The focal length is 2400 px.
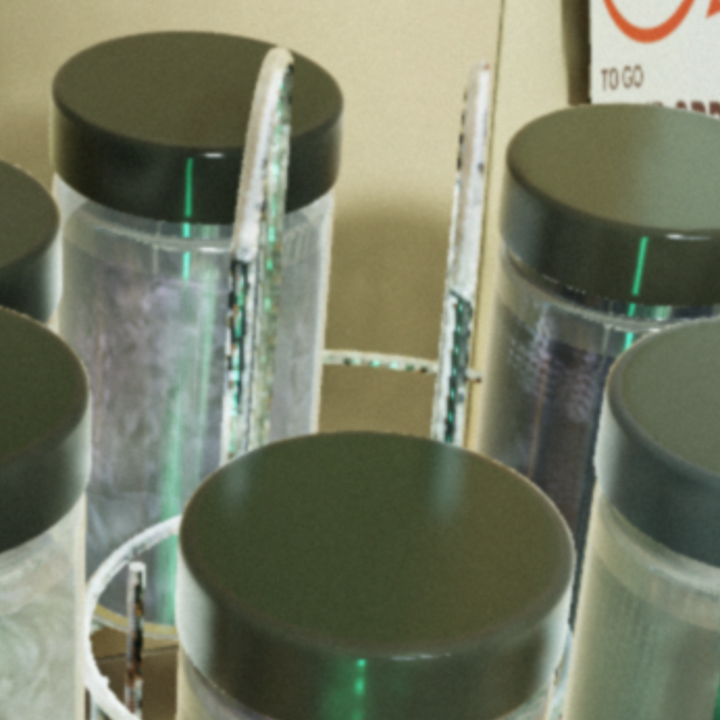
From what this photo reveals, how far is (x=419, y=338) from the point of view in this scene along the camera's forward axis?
544mm

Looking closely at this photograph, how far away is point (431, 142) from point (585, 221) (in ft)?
0.601

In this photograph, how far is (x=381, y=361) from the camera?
1.398ft

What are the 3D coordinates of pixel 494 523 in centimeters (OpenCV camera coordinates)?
(1.5, 1.9, 27.3)

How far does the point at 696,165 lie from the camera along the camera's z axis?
0.359 m

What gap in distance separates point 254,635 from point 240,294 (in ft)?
0.166

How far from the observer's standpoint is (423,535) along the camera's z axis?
270 millimetres

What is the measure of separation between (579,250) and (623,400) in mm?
50

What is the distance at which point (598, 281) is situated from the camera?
13.59 inches

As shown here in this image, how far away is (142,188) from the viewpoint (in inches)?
13.96

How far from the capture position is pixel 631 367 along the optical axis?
0.306 m

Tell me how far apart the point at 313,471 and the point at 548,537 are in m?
0.029

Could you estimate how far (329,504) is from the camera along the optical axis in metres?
0.274

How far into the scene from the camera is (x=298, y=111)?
0.365 m

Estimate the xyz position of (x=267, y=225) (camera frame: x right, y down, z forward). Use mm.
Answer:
(-13, -19, 349)

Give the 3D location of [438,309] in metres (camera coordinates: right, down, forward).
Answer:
(0.018, -0.011, 0.543)
